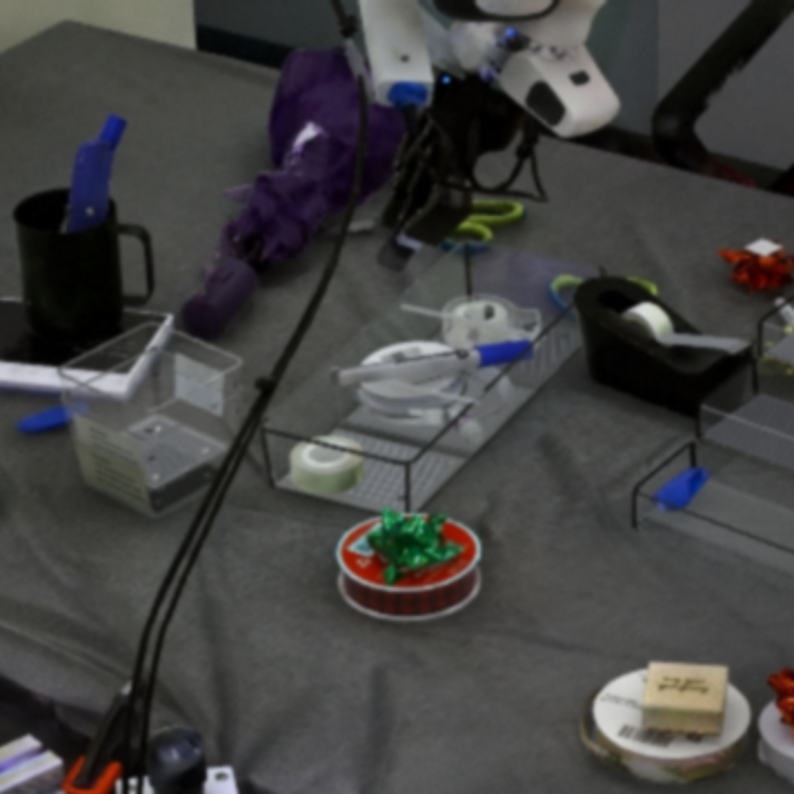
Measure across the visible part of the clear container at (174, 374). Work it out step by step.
True span ≈ 10.7 cm
Opposite edges: (87, 411), (215, 347)
Apparent span = √((215 - 87)² + (411 - 347)²) = 143 px
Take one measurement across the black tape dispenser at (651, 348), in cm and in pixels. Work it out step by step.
True span ≈ 7.5 cm
Opposite edges: (629, 395), (671, 307)
Apparent span = √((671 - 629)² + (395 - 307)²) = 98 px
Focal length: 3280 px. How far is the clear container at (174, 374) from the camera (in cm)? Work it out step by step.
Depth = focal length · true span / apparent span = 3280 · 10.7 / 143 = 245.4 cm
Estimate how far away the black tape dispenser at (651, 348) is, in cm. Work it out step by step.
Depth = focal length · true span / apparent span = 3280 · 7.5 / 98 = 251.0 cm
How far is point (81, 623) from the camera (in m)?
2.259
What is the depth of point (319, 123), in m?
2.797
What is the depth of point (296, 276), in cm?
270.3
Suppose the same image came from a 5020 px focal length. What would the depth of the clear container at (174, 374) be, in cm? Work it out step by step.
Depth = focal length · true span / apparent span = 5020 · 10.7 / 143 = 375.6 cm
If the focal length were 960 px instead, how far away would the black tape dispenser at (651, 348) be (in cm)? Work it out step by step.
Depth = focal length · true span / apparent span = 960 · 7.5 / 98 = 73.5 cm
